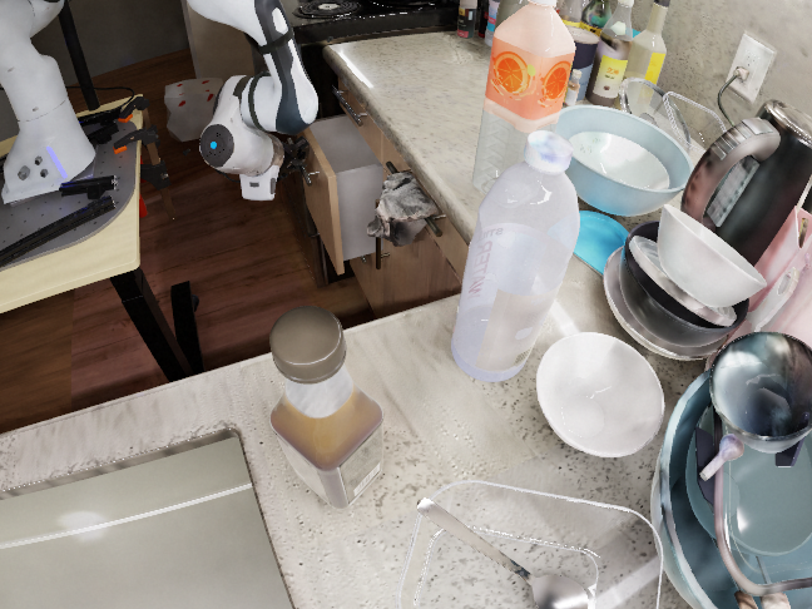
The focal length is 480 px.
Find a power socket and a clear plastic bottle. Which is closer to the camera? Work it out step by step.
Power socket: at (747, 59), depth ≈ 61.8 cm
Clear plastic bottle: at (493, 290), depth ≈ 36.3 cm
Depths: 36.3 < 61.8
Answer: clear plastic bottle
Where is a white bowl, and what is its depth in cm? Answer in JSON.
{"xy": [623, 390], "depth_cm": 43.1}
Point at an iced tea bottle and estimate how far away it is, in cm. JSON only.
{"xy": [327, 420], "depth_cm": 27.0}
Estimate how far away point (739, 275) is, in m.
0.381
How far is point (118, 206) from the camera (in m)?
0.723
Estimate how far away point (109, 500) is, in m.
0.451
